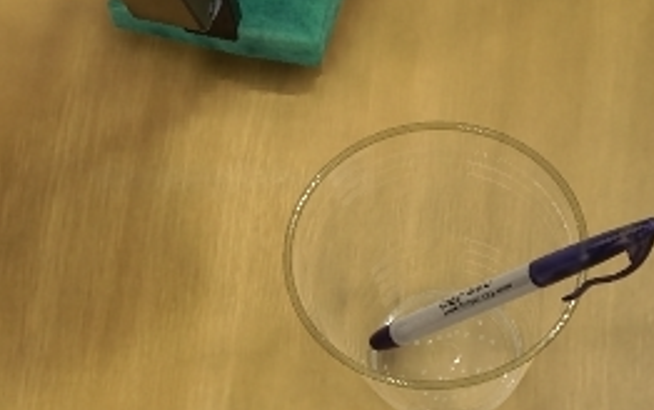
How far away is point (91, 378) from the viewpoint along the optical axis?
95.1 cm

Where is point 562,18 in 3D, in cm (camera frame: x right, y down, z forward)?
(8.6, -6.8, 101.0)

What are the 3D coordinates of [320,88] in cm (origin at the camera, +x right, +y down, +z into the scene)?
(-0.2, -4.2, 100.3)

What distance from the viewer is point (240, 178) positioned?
987mm

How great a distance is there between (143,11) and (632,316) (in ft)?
0.642

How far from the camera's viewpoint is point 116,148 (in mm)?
998

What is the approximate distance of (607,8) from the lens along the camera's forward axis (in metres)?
1.010

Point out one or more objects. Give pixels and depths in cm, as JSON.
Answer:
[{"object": "purple capped pen", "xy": [570, 261], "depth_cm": 85.6}]

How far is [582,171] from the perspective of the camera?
0.977 metres

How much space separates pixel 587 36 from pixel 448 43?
5.1cm

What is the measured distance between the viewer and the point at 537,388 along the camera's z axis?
0.936m

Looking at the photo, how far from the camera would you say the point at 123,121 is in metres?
1.003

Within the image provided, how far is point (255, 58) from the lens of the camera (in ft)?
3.321
